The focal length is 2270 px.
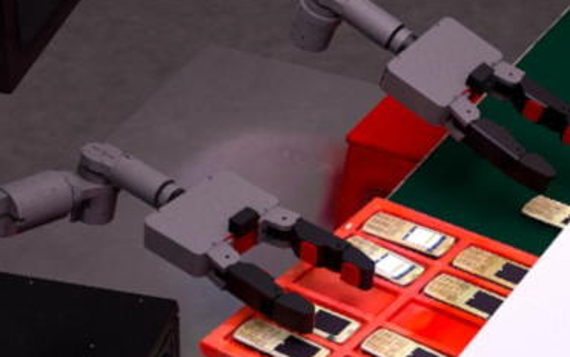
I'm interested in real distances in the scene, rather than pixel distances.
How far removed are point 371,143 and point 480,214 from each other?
797 millimetres

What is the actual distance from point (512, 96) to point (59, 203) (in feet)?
2.351

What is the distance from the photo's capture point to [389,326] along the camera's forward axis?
3.132m

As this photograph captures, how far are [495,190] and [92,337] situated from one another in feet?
2.457

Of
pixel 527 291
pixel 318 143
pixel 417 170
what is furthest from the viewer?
pixel 318 143

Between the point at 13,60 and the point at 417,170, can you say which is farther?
the point at 417,170

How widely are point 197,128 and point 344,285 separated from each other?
1.883 meters

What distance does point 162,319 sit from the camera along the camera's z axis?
12.476ft

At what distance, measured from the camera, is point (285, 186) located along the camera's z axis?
487.4 centimetres

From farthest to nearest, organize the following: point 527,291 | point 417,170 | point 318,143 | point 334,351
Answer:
1. point 318,143
2. point 417,170
3. point 334,351
4. point 527,291

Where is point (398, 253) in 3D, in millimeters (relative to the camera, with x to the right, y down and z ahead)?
(165, 108, 3284)

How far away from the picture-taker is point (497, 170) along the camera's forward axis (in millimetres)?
3506

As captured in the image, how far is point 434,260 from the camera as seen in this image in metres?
3.264

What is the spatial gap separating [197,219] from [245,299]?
152 mm

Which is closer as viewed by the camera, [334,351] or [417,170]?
[334,351]

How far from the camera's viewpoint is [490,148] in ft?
10.942

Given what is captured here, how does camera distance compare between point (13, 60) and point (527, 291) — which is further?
point (13, 60)

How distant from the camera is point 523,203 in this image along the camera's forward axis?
3.426 m

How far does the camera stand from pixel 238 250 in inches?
126.24

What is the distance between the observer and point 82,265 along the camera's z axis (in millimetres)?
4634

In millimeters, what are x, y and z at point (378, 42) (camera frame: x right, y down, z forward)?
(142, -207, 3448)

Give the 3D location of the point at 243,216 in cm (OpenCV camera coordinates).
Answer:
(-5.8, 5.3, 317.5)

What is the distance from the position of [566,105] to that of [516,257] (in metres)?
0.284
